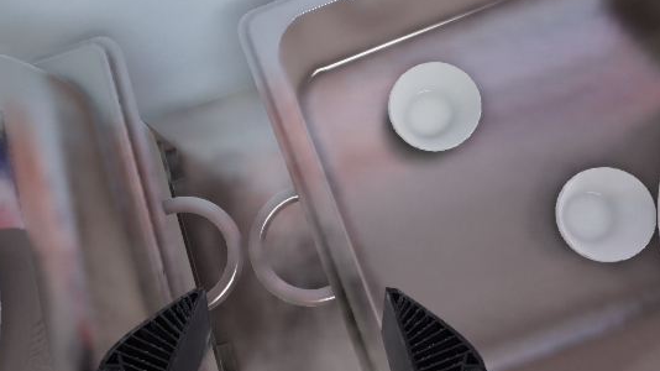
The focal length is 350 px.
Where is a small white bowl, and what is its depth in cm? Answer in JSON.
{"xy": [425, 104], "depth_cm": 29.6}
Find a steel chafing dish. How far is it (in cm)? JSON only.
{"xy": [168, 259], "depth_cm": 23.5}
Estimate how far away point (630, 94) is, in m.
0.292
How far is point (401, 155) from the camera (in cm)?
29.8
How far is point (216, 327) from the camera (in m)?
0.428
